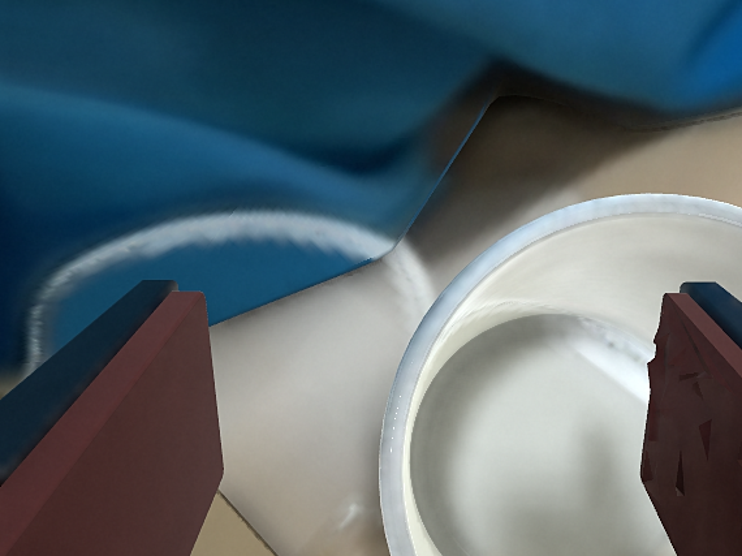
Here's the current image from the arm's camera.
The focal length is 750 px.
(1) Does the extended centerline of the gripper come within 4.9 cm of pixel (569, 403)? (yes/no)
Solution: No
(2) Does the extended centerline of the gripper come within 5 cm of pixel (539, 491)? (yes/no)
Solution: No
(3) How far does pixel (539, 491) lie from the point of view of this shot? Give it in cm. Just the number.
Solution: 19.0
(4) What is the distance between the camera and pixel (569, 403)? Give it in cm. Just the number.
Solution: 19.4
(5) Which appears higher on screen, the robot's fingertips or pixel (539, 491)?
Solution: The robot's fingertips
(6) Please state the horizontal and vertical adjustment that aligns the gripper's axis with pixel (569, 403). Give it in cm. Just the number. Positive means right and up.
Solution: (3.8, -5.8)
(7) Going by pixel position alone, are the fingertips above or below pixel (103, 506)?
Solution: Above
